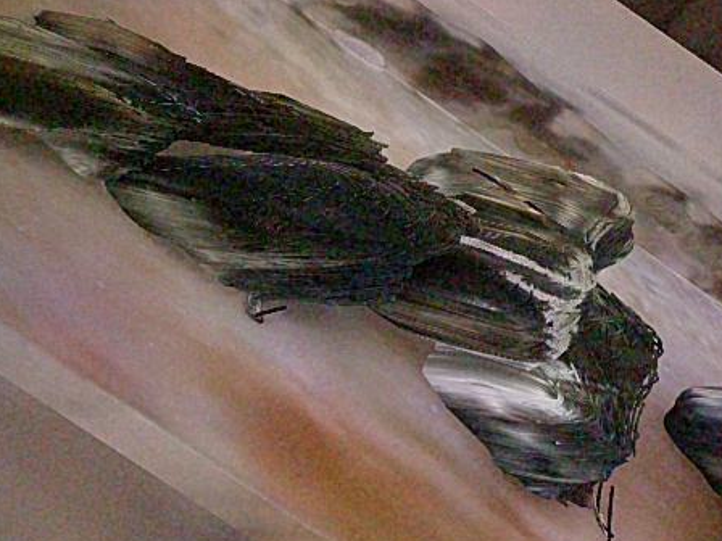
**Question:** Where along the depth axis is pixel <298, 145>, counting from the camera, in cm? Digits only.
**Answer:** 104.8

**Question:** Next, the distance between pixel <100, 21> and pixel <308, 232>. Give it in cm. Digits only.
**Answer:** 15.5

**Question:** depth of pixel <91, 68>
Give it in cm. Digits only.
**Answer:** 98.5

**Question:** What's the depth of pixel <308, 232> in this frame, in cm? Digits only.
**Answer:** 98.1

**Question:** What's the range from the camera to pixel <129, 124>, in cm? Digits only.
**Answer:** 96.3

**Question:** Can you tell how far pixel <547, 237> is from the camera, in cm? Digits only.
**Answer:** 109.5

